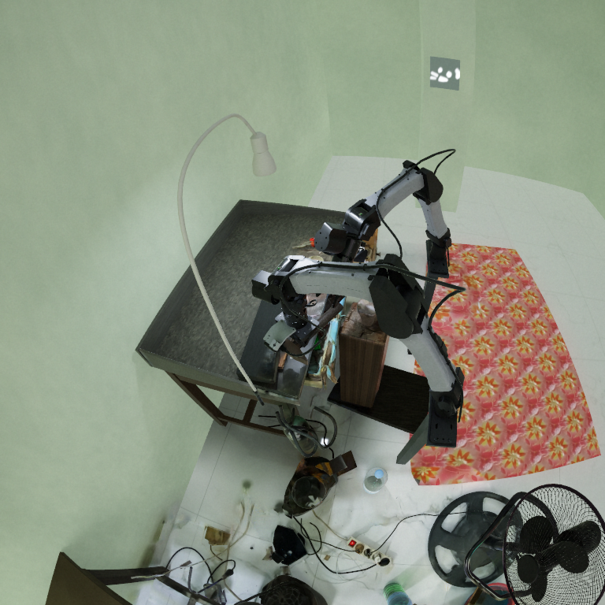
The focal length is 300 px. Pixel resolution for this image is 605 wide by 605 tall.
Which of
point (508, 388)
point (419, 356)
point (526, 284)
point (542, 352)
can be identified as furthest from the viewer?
point (526, 284)

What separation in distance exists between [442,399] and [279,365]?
1.522 feet

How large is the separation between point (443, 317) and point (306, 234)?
103.1 centimetres

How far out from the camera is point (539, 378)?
131.4 cm

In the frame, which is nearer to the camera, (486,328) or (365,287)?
(365,287)

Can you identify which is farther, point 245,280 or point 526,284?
point 526,284

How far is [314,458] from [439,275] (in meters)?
0.968

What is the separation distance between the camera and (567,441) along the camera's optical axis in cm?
102.9

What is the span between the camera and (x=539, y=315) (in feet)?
5.221

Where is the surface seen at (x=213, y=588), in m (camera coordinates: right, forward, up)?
(-0.382, 0.820, -1.232)

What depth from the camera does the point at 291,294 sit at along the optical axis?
618 millimetres

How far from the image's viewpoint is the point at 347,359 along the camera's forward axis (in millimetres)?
1109

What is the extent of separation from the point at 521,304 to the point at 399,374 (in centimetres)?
109.8

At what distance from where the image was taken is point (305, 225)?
134.8 centimetres

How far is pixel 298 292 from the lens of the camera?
0.604 metres

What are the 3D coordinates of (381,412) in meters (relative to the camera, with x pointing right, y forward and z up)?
(0.386, 1.351, -0.536)

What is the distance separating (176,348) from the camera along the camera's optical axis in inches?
37.84
